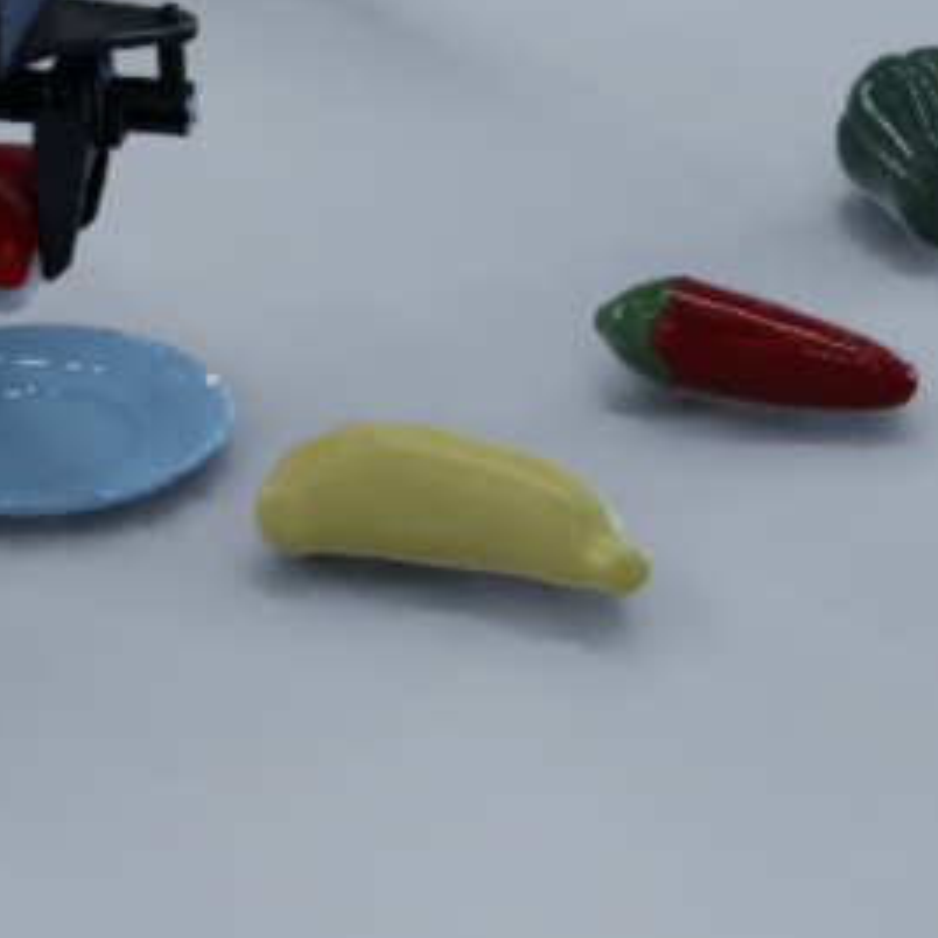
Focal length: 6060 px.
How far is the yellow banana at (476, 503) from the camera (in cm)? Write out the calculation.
Physical size ≈ 8.3 cm
Endpoints: (266, 478), (622, 521)
Size in pixels = √((622 − 266)² + (521 − 478)²) = 359 px
Depth = focal length × physical size / size in pixels = 6060 × 8.3 / 359 = 140.1 cm
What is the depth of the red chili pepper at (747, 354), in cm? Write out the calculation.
Physical size ≈ 8.0 cm
Endpoints: (599, 311), (908, 402)
Size in pixels = √((908 − 599)² + (402 − 311)²) = 322 px
Depth = focal length × physical size / size in pixels = 6060 × 8.0 / 322 = 150.6 cm
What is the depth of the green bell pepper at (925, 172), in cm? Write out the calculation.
Physical size ≈ 5.4 cm
Endpoints: (925, 45), (925, 245)
Size in pixels = 245 − 45 = 200 px
Depth = focal length × physical size / size in pixels = 6060 × 5.4 / 200 = 163.6 cm
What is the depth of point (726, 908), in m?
1.281
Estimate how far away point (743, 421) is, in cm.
147.7
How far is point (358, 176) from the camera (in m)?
1.588
